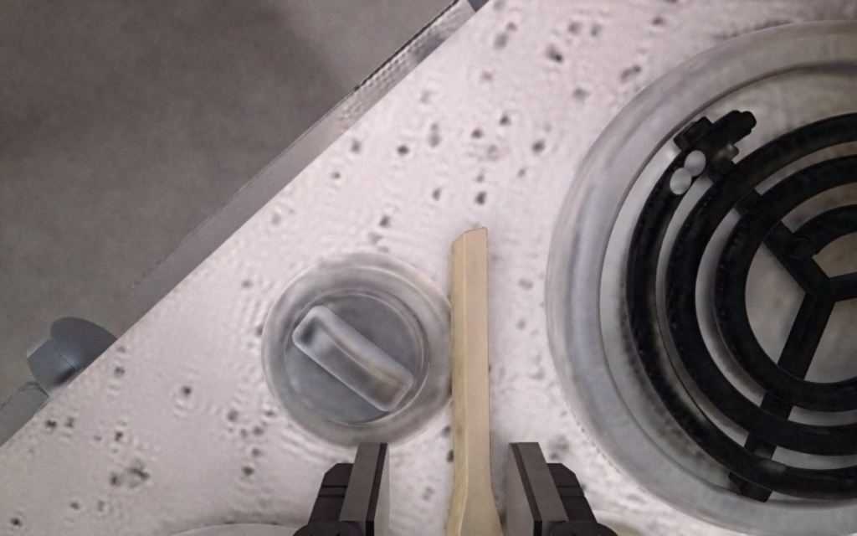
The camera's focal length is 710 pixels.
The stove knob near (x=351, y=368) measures four centimetres across.
